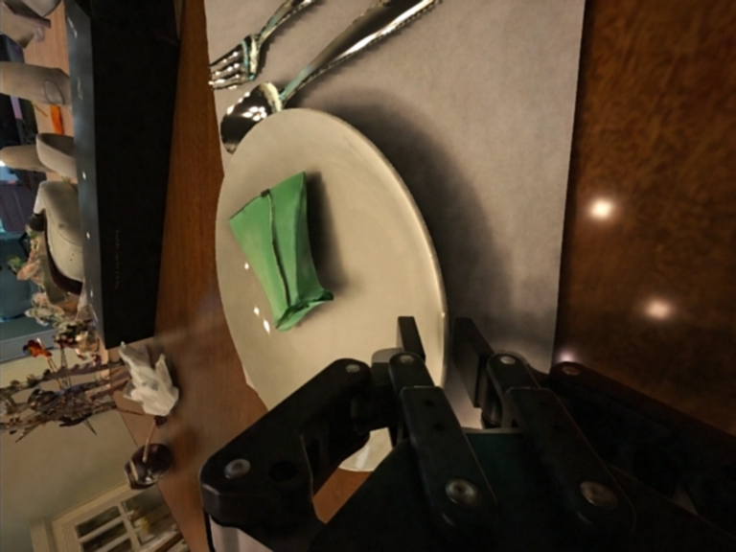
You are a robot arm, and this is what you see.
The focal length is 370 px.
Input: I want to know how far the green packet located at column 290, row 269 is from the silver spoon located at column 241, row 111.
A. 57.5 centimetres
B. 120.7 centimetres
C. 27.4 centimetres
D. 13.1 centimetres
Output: D.
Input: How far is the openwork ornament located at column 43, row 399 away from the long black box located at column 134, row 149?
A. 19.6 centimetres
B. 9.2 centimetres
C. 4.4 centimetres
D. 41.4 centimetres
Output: D.
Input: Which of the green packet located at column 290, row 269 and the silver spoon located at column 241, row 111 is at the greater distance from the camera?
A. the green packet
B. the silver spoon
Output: B.
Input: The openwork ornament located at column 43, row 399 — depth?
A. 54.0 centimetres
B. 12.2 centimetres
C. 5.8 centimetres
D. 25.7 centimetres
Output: A.
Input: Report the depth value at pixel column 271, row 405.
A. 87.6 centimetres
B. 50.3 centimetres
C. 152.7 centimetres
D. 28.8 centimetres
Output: D.
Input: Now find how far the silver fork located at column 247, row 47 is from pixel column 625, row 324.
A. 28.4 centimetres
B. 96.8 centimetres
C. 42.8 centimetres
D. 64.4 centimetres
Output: A.
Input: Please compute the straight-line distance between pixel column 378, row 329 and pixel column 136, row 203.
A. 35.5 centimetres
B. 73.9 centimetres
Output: A.
